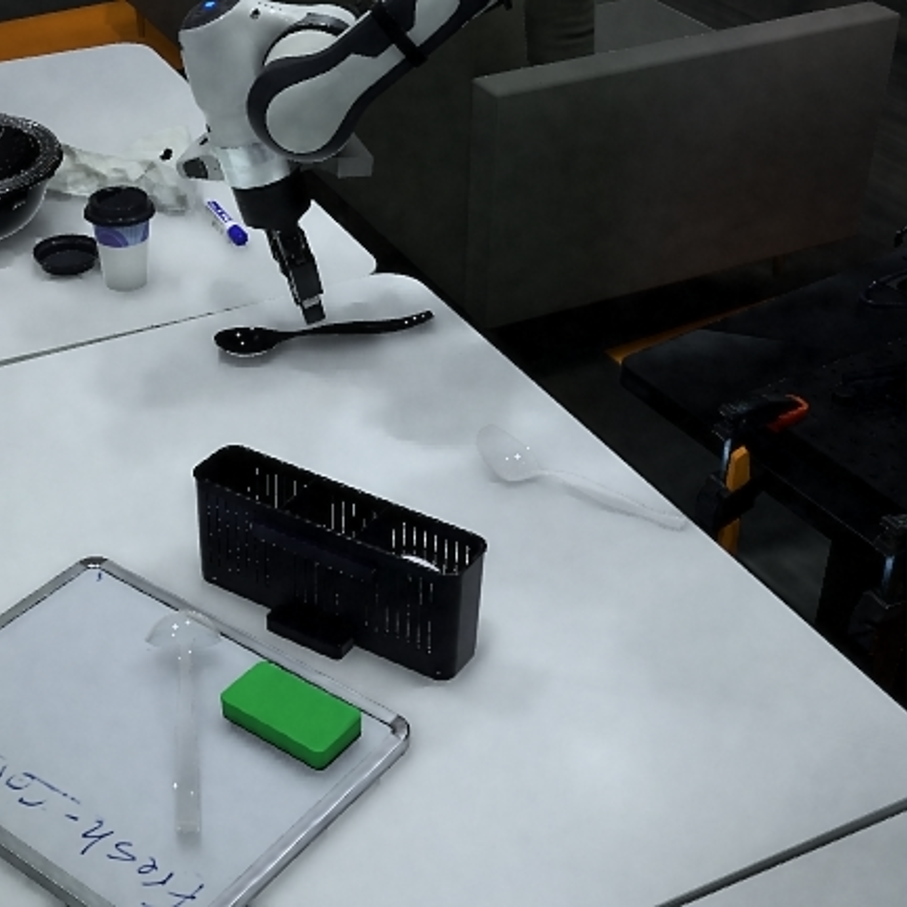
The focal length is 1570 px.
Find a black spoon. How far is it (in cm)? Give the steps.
Location: (252, 345)
Endpoints: (216, 344), (415, 327)
Span in pixels = √((415 − 216)² + (344 − 327)²) = 200 px
Physical span ≈ 22.3 cm
Distance = focal length × physical span / span in pixels = 1570 × 22.3 / 200 = 175.1 cm
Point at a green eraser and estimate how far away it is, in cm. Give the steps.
Location: (324, 740)
Endpoints: (235, 682), (349, 747)
Span in pixels = √((349 − 235)² + (747 − 682)²) = 131 px
Physical span ≈ 10.6 cm
Distance = focal length × physical span / span in pixels = 1570 × 10.6 / 131 = 127.0 cm
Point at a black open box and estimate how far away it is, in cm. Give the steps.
Location: (255, 530)
Endpoints: (197, 518), (478, 624)
Span in pixels = √((478 − 197)² + (624 − 518)²) = 300 px
Physical span ≈ 26.0 cm
Distance = focal length × physical span / span in pixels = 1570 × 26.0 / 300 = 136.1 cm
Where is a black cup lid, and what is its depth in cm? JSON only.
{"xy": [70, 259], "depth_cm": 190.5}
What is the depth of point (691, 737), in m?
1.219
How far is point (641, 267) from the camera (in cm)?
297.4
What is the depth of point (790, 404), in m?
1.476
